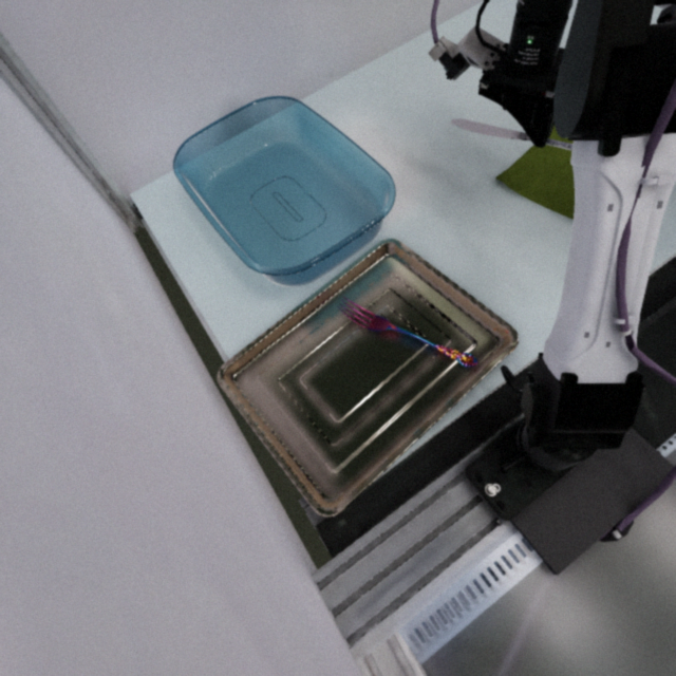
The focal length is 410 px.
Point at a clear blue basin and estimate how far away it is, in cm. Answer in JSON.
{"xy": [231, 166], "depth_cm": 80.4}
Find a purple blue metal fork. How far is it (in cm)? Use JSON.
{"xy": [376, 324], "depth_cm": 59.9}
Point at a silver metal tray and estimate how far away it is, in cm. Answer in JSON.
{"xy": [383, 393], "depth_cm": 55.4}
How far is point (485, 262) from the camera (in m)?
0.628
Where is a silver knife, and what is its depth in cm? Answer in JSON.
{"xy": [475, 126], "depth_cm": 61.6}
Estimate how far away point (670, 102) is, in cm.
25.5
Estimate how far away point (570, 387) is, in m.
0.360
